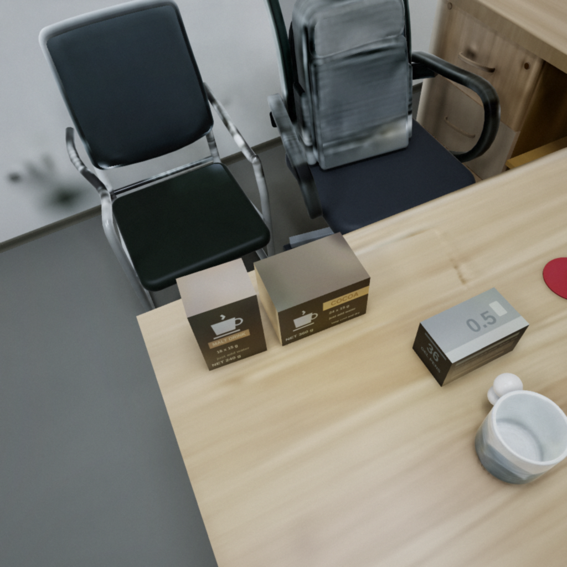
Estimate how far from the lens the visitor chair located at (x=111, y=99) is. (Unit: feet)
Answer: 4.7ft
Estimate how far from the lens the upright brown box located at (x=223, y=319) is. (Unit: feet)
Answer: 2.2ft
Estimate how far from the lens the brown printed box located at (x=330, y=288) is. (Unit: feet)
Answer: 2.3ft
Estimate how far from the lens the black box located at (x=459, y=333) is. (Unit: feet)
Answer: 2.2ft
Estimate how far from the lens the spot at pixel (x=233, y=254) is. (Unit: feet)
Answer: 4.8ft
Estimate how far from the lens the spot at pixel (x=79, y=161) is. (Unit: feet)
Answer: 4.6ft
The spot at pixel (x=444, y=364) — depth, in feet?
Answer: 2.2ft
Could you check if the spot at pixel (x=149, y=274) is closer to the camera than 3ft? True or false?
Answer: false
